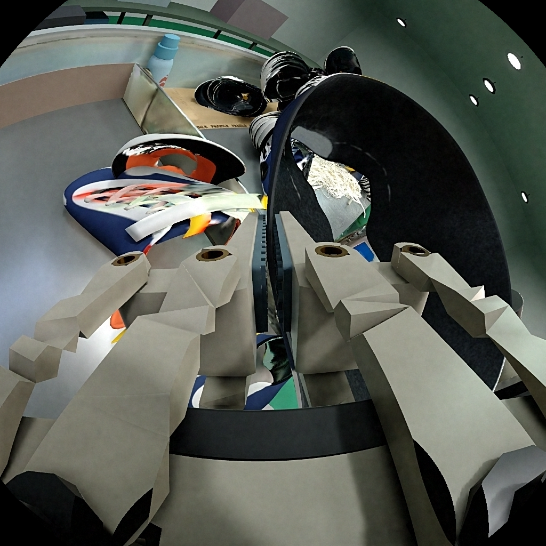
Check whether the distance from the camera to the shoe uppers at (300, 74) exceeds 300 millimetres. (yes/no)
Answer: yes
is the divider panel at (143, 99) further away than 900 millimetres from cam
(yes/no)
Answer: no
Of pixel (470, 363) and the orange lined shoe at (109, 215), which is a longer way from the camera?
Answer: the orange lined shoe at (109, 215)
